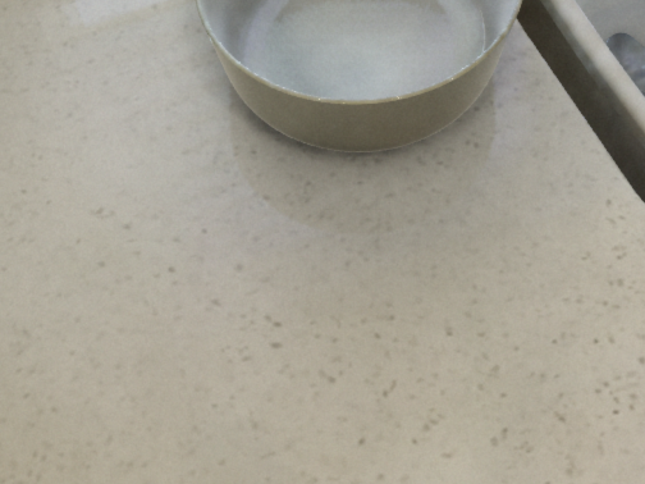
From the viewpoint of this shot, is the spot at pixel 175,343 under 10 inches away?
no
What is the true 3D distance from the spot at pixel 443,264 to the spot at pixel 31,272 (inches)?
8.8
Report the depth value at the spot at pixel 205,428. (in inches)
18.1
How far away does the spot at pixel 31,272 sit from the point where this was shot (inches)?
19.9
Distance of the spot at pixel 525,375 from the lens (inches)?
18.3
